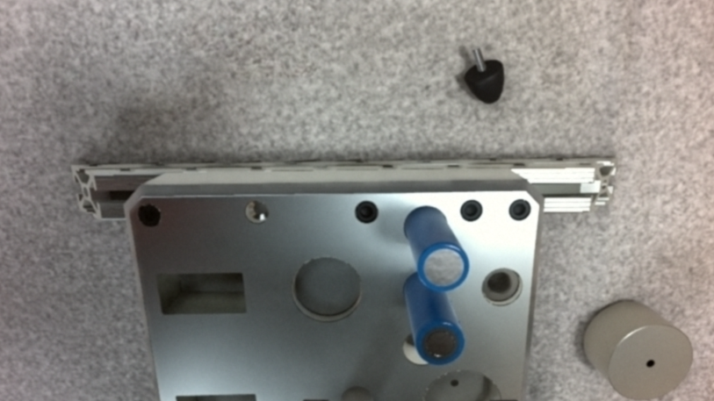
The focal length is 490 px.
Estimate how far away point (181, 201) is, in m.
0.207
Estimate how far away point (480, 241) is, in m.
0.216
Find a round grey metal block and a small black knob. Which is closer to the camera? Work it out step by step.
Round grey metal block: pixel (639, 332), depth ~ 27.0 cm
Small black knob: pixel (484, 82), depth ~ 23.9 cm
Depths: 23.9 < 27.0
Closer: small black knob
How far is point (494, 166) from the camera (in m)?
0.246
